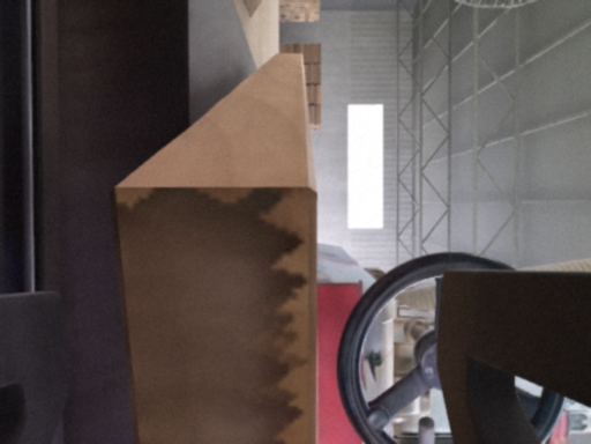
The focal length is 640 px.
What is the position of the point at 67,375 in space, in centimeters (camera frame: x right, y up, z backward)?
(-3.2, -2.1, -9.0)

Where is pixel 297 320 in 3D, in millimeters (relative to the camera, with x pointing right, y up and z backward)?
(0, -11, -71)

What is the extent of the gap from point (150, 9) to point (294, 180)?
20.0cm

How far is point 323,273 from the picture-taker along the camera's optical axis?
899 millimetres

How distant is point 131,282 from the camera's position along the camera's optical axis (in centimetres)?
7.0

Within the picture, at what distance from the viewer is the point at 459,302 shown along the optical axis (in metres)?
0.08

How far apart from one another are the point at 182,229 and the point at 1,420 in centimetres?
3.2

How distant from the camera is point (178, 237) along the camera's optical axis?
6.8 cm

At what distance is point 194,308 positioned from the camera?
0.07 meters

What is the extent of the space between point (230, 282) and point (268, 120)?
0.06 m

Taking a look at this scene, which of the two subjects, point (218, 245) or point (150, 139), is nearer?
point (218, 245)

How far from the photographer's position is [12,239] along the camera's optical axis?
0.20 metres

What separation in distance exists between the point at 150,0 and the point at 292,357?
207 millimetres

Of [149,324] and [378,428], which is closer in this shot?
[149,324]

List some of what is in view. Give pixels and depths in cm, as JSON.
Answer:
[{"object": "black handwheel", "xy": [358, 324], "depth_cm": 61.3}, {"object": "plank", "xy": [241, 220], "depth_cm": 6.8}]

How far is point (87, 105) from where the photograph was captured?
0.25 metres

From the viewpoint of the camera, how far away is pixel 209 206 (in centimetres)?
6.7

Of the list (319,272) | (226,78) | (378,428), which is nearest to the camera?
(226,78)
